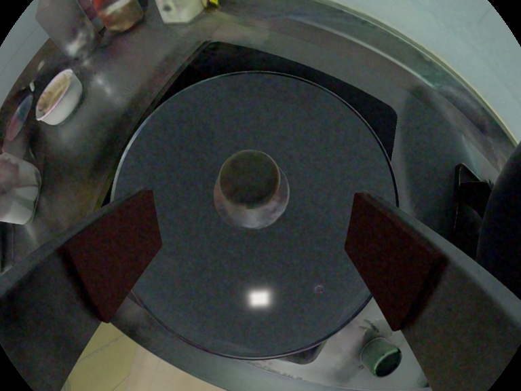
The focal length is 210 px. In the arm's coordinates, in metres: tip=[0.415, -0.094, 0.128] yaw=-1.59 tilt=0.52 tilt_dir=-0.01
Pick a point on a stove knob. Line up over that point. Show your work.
Stove knob: at (376, 360)
Where the gripper would land: (256, 230)
Gap right in the image ≈ 0.129 m
Gap up in the image ≈ -0.146 m
Image right, in the arm's axes = (cos(yaw), sin(yaw)) = (cos(-1.59), sin(-1.59)) = (-0.019, -1.000)
Image up, in the arm's axes = (-sin(yaw), cos(yaw)) = (1.000, -0.019)
Move = gap right × image right + gap up × image up = 0.129 × (-0.019, -1.000) + (-0.146) × (1.000, -0.019) = (-0.148, -0.126) m
New position = tip + move = (0.415, -0.094) + (-0.148, -0.126) = (0.267, -0.220) m
Distance to move = √((-0.148)² + (-0.126)²) = 0.194 m
Lined up to begin with (within 0.02 m)? 0.194 ≥ 0.02, so no
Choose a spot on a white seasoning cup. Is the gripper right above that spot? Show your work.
White seasoning cup: at (57, 107)
Where the gripper would land: (256, 230)
Gap right in the image ≈ -0.339 m
Gap up in the image ≈ 0.175 m
Image right, in the arm's axes = (cos(yaw), sin(yaw)) = (cos(-1.59), sin(-1.59)) = (-0.019, -1.000)
Image up, in the arm's axes = (-sin(yaw), cos(yaw)) = (1.000, -0.019)
Move = gap right × image right + gap up × image up = -0.339 × (-0.019, -1.000) + 0.175 × (1.000, -0.019) = (0.181, 0.336) m
New position = tip + move = (0.415, -0.094) + (0.181, 0.336) = (0.596, 0.242) m
Distance to move = √(0.181² + 0.336²) = 0.382 m
Lined up (within 0.02 m)? 0.382 ≥ 0.02, so no
